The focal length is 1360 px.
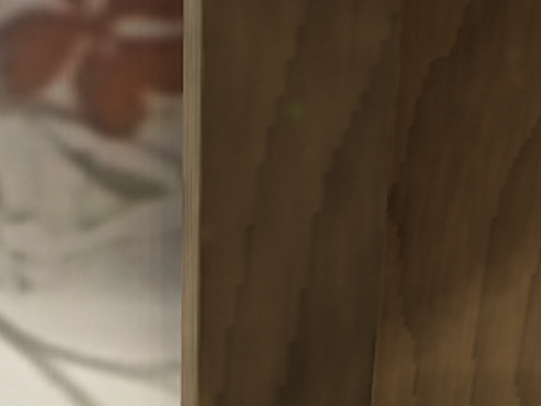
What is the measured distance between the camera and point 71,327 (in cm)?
10.4

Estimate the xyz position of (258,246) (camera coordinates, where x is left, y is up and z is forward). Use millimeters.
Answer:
(1, -2, 59)

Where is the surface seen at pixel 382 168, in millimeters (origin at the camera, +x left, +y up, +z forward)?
(-5, 1, 58)

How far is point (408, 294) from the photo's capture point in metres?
0.099

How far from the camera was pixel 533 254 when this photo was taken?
0.099 m

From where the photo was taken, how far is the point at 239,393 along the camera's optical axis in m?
0.061

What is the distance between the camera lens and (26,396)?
106mm

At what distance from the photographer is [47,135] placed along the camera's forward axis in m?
0.098

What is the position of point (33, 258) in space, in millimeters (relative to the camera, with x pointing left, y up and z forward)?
(18, -4, 102)

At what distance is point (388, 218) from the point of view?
0.318 ft

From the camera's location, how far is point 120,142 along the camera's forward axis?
99 millimetres

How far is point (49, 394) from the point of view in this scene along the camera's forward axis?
106mm
